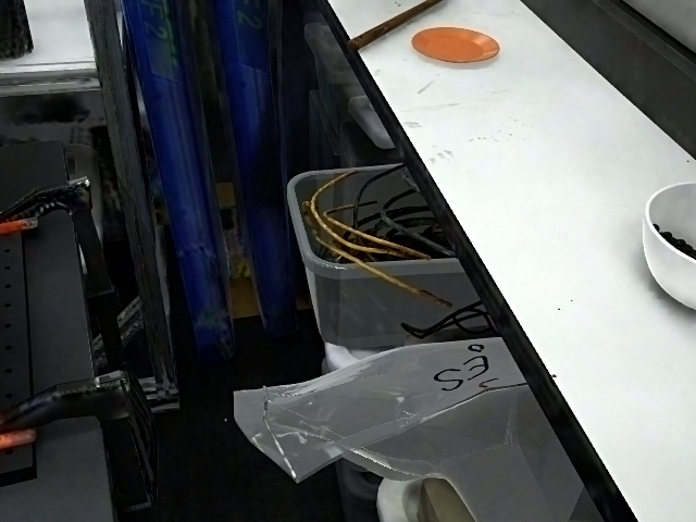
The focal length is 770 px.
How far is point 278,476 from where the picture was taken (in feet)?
4.80

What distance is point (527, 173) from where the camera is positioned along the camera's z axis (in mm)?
667

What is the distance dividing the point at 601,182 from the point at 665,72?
15.2cm

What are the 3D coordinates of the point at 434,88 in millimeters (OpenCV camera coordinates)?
(89, -178, 798)

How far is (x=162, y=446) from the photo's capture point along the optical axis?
151.1cm

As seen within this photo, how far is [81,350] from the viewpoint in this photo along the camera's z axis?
587 millimetres

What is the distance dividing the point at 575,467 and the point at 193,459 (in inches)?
45.37

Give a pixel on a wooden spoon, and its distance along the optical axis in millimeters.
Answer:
(387, 26), 904 millimeters

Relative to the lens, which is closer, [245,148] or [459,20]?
[459,20]

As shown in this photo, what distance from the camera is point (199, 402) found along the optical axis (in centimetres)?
160.4

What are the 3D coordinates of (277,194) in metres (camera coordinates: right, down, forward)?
(-0.135, -0.129, 1.488)

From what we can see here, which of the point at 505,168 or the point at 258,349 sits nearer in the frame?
the point at 505,168

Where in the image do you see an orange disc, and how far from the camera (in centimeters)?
(475, 46), 88.5 centimeters

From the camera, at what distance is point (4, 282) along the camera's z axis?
63.0cm

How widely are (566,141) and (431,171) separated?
0.14 metres

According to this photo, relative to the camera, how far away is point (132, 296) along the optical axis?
6.083 feet

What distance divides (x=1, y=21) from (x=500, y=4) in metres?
0.69

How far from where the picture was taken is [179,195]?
1418 mm

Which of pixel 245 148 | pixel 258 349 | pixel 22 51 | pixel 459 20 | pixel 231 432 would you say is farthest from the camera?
pixel 258 349

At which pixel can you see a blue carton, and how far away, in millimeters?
[173,101], 1308 millimeters
